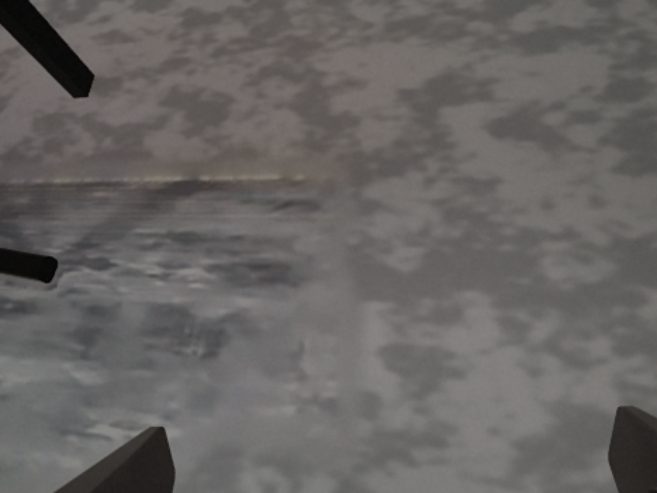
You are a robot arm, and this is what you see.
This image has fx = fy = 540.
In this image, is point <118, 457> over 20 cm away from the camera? No.
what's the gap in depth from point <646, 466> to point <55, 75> 84.8 cm.
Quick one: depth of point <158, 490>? 10.5 cm.
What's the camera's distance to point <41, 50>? 88.1 cm.
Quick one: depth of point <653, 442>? 8.8 cm.
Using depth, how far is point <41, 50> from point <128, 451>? 96.3 cm.
